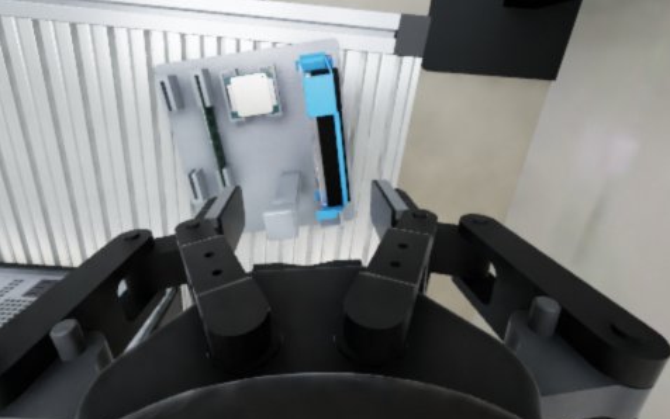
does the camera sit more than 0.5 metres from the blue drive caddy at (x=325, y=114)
no
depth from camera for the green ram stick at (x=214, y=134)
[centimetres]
About 34.8 centimetres.
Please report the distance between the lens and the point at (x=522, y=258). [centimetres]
Its depth is about 9.1 centimetres.
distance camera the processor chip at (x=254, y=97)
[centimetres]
Depth: 33.4 centimetres.
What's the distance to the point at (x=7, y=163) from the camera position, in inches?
It's 14.5 inches away.
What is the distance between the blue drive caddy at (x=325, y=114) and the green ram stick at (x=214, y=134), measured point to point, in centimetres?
18.8 centimetres or so.
